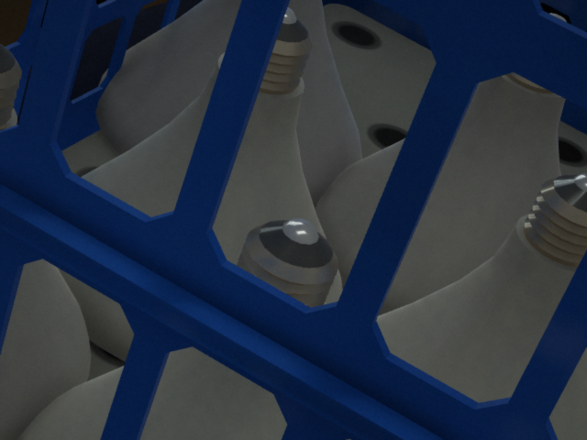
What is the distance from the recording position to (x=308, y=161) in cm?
69.0

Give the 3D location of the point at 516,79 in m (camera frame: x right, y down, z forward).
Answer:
(0.087, -0.055, 0.641)

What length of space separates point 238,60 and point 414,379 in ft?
0.18

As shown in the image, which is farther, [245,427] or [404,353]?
[404,353]

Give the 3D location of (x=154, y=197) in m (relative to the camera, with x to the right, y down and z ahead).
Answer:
(-0.049, -0.008, 0.586)

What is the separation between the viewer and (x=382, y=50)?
0.85m

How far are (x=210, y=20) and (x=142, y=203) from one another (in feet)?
0.42

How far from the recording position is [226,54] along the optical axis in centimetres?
23.9

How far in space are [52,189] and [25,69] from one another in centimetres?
38.1

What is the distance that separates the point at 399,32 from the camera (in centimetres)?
87.6

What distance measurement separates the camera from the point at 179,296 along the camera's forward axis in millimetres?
257

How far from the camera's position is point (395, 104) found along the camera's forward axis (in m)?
0.81

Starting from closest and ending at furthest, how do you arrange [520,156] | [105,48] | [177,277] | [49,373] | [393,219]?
[393,219] → [177,277] → [49,373] → [520,156] → [105,48]

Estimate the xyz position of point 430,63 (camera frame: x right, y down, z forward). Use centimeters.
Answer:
(7.1, -8.1, 85.3)

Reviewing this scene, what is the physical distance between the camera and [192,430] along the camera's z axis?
1.557 feet

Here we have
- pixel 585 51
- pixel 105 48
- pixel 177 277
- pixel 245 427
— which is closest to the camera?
pixel 585 51

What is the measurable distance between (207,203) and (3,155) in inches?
1.46

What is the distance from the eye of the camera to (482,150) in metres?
0.65

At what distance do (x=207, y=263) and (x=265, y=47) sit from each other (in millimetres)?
39

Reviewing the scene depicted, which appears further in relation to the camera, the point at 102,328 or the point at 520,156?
the point at 520,156

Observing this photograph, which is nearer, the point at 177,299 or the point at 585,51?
the point at 585,51

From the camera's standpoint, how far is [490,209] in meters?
0.65
